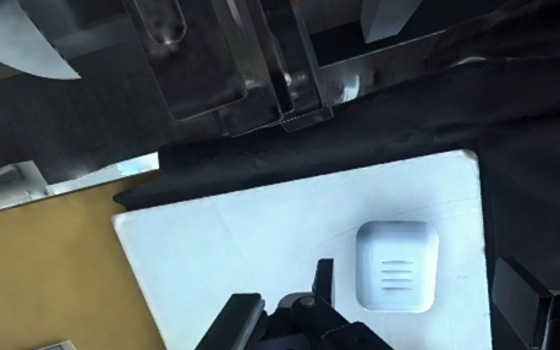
**What distance separates the small block near [386, 277] from the camera? Give it in m.**
~0.173 meters

**What distance separates the spot at [520, 160] from the camera? Give it in m.**
~0.167 meters

**What distance separates the spot at [477, 239] from the camera? Give it in m.**
~0.179 meters

**What distance separates the spot at [198, 295] from the camera? Give it in m.**
~0.221 meters

**What distance separates the spot at [366, 231] from the camera? Give it in m.**
~0.175 meters

**What distance separates the spot at [199, 198] from the camera? Give it in m.**
~0.209 meters

